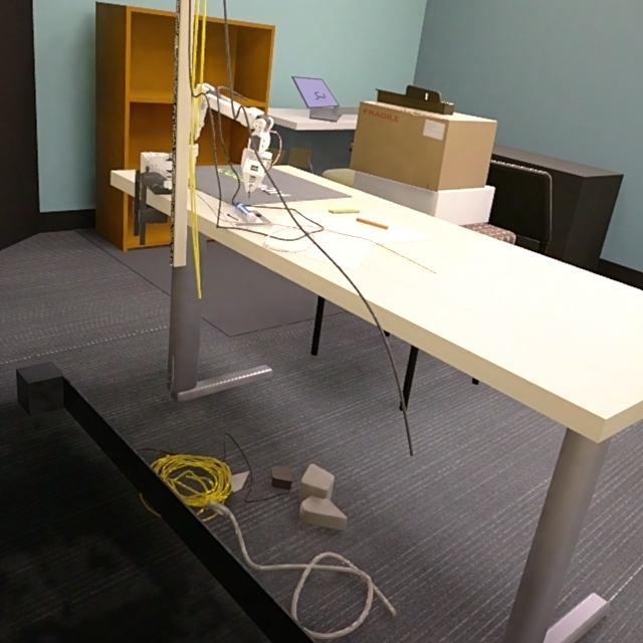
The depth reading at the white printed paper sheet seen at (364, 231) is 1.58 m.
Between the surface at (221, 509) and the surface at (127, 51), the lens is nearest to the surface at (221, 509).
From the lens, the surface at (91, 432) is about 1.94 m away.
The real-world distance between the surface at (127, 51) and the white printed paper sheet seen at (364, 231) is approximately 2.06 m.
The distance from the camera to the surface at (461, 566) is 1.66 m.
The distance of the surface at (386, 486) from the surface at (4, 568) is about 0.97 m.
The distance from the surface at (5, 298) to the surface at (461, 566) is 2.06 m.
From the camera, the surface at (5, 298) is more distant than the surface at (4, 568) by 1.28 m.
